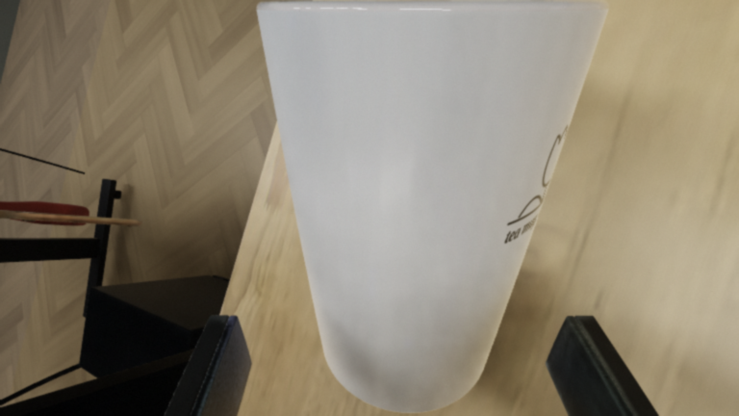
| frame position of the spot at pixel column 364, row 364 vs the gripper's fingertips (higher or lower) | lower |
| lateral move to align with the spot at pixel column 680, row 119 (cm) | right 11.3 |
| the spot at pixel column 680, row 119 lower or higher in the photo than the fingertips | higher |
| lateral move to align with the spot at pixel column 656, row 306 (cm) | right 10.2 |
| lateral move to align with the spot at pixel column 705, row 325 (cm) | right 11.4 |
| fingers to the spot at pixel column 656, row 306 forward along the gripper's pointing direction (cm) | 1.9 |
